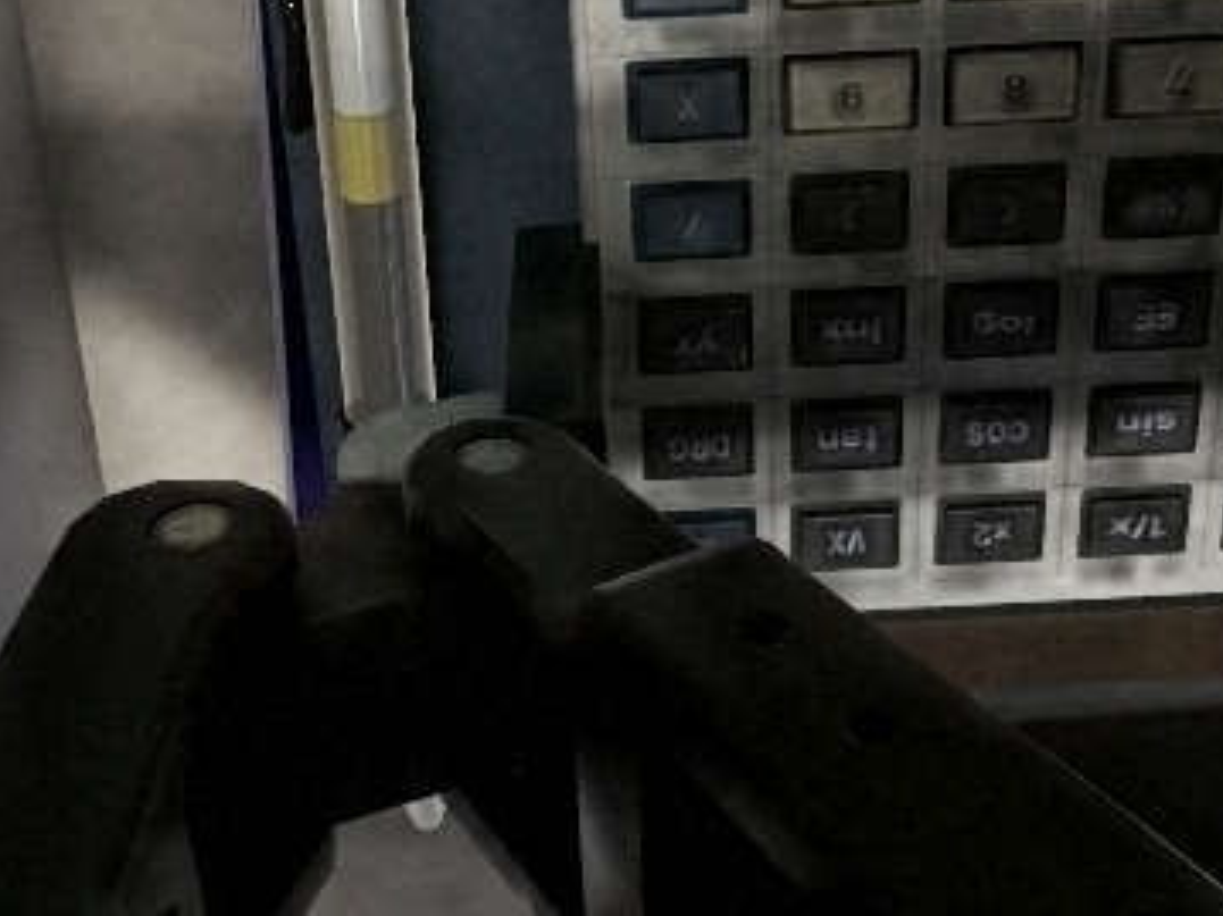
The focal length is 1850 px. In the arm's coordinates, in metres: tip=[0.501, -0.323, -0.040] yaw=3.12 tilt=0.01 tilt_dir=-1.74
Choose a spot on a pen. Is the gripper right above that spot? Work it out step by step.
Pen: at (355, 49)
Spot straight below the gripper: (923, 177)
Gap right in the picture ≈ -0.055 m
Gap up in the picture ≈ 0.019 m
Picture right, in the arm's axes = (cos(yaw), sin(yaw)) = (cos(3.12), sin(3.12)) = (-1.000, 0.022)
Picture up, in the arm's axes = (-sin(yaw), cos(yaw)) = (-0.022, -1.000)
Move = gap right × picture right + gap up × picture up = -0.055 × (-1.000, 0.022) + 0.019 × (-0.022, -1.000) = (0.055, -0.020) m
Goal = tip + move = (0.501, -0.323) + (0.055, -0.020) = (0.556, -0.343) m
Length of the move = √(0.055² + (-0.020)²) = 0.059 m
Lined up (within 0.02 m)? 0.059 ≥ 0.02, so no
